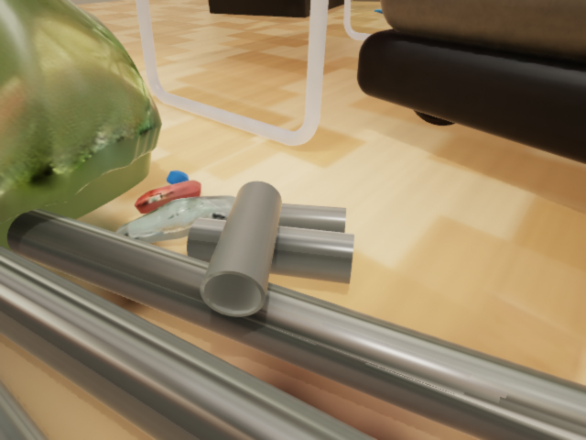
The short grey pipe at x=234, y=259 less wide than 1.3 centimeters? no
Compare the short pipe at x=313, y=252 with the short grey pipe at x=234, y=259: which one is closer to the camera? the short grey pipe
